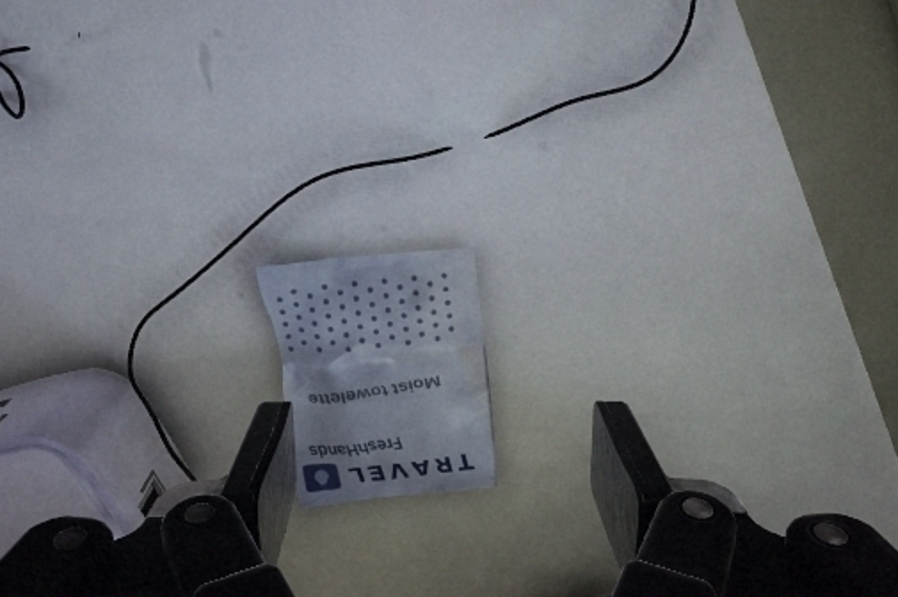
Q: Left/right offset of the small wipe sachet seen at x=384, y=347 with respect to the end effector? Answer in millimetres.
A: Left 15 mm.
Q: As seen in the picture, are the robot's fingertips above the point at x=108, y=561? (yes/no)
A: Yes.
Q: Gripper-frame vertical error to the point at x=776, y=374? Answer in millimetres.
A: Down 12 mm.
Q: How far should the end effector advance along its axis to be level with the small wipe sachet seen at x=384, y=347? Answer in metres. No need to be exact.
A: 0.05 m.
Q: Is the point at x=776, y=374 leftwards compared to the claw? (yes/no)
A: No.
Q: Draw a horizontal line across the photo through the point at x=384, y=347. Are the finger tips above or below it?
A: Below.
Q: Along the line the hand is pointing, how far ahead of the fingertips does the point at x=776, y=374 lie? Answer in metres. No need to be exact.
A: 0.05 m.
